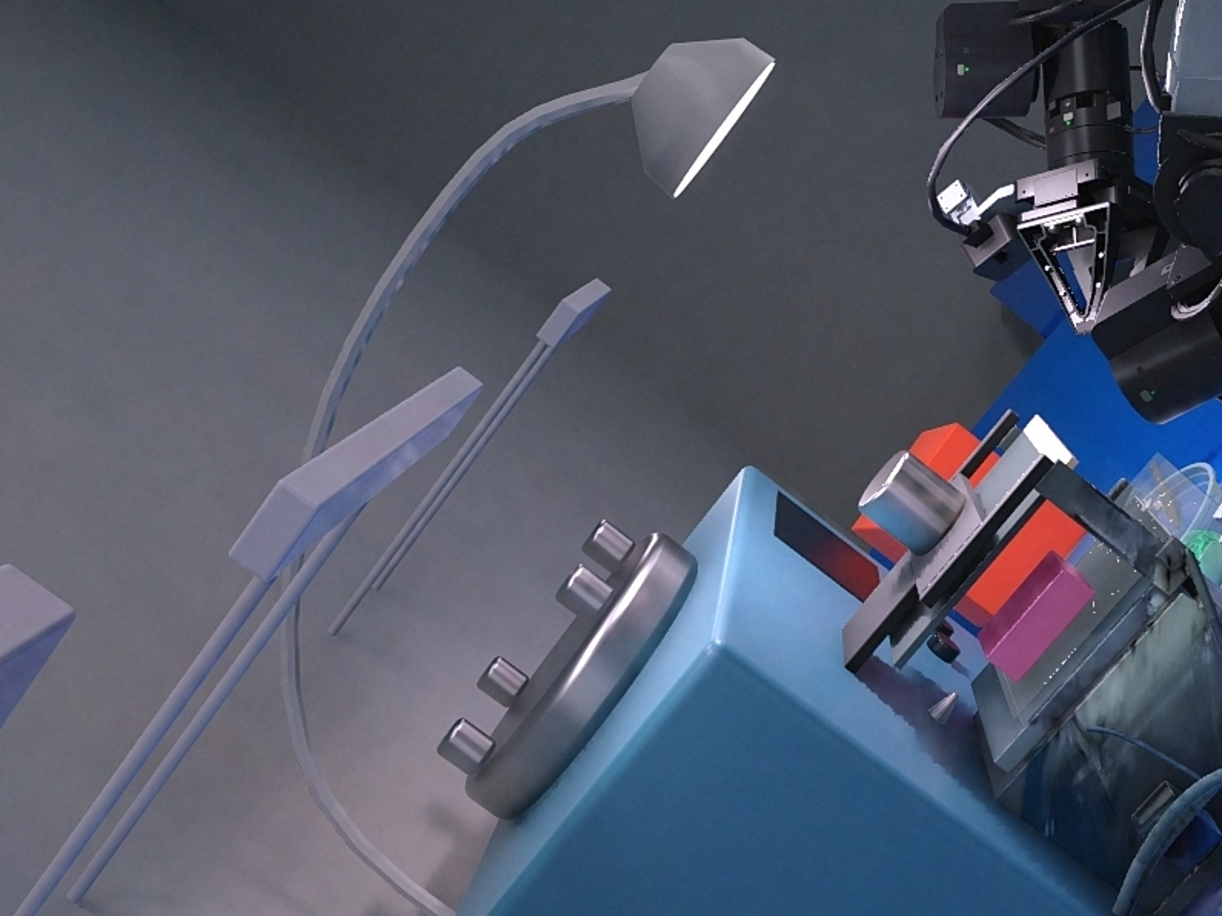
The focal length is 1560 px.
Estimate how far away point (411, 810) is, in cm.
117.9
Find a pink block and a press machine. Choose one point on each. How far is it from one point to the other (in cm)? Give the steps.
Pink block: at (1019, 640), depth ≈ 91.6 cm
Press machine: at (1161, 729), depth ≈ 88.1 cm
Gap in the image plane ≈ 8.9 cm
Depth gap = 91.6 - 88.1 = 3.5 cm
Straight-line distance = √(gap in the image plane² + depth gap²) = √(8.9² + 3.5²) = 9.6 cm
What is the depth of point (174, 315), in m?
1.698
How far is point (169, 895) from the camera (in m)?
0.919
